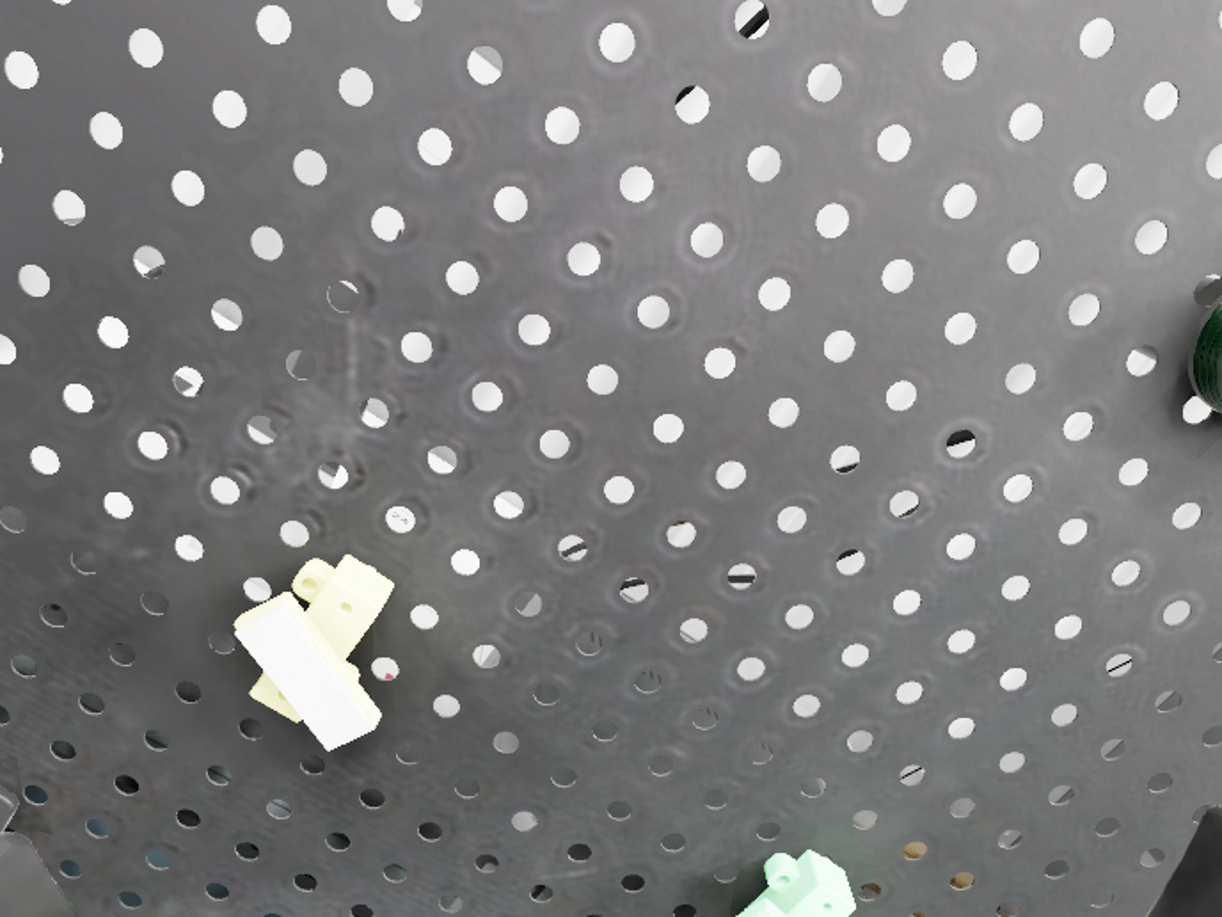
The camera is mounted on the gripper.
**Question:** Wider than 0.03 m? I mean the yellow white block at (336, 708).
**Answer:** no

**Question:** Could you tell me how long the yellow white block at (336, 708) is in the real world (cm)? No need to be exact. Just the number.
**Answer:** 3

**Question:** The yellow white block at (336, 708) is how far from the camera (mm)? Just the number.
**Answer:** 178

